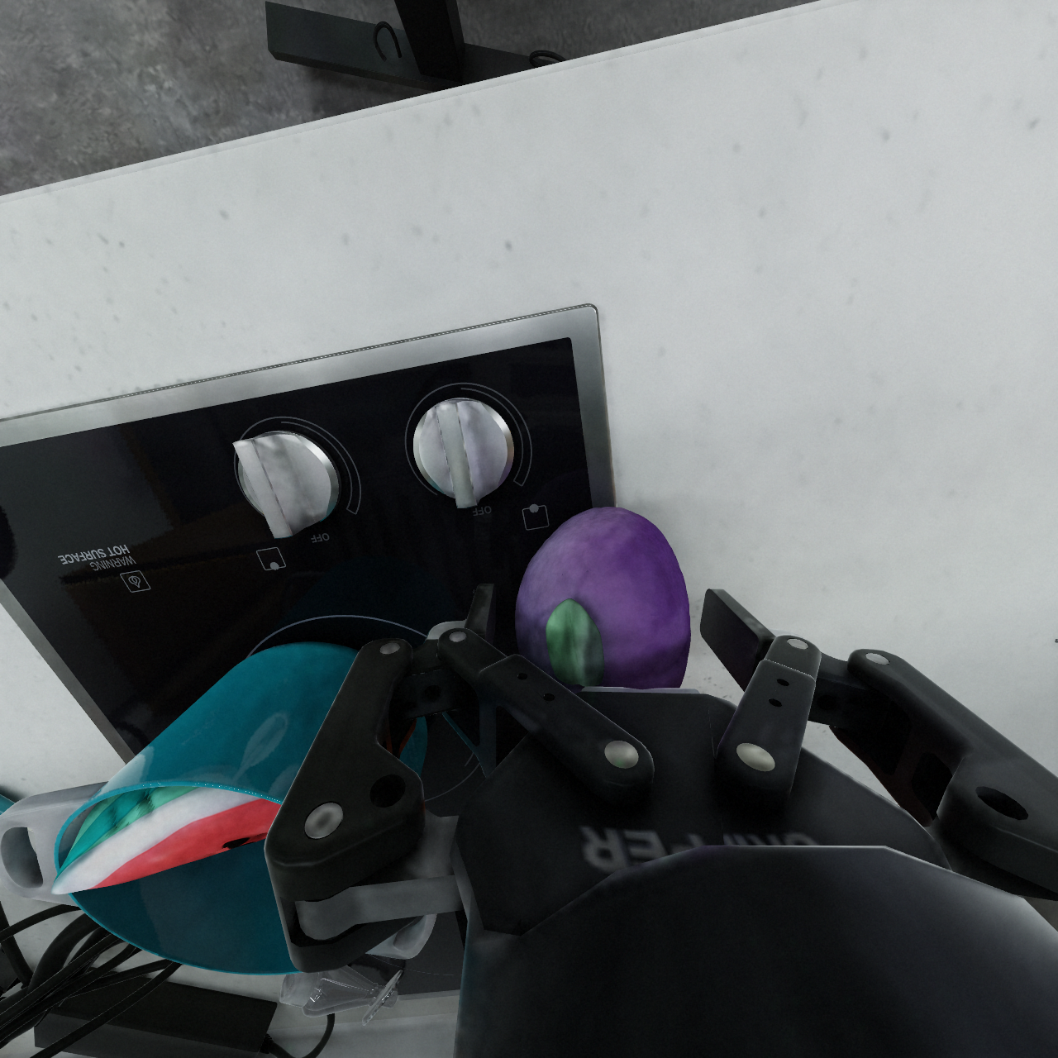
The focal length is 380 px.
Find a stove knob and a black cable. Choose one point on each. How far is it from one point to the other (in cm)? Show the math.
Stove knob: at (281, 471), depth ≈ 15.1 cm
Black cable: at (79, 960), depth ≈ 23.1 cm
Gap across the image ≈ 33.1 cm
Depth gap = 23.1 - 15.1 = 8.0 cm
Straight-line distance = √(gap across the image² + depth gap²) = √(33.1² + 8.0²) = 34.1 cm
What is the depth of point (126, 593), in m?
0.185
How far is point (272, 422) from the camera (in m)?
0.156
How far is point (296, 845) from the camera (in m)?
0.058
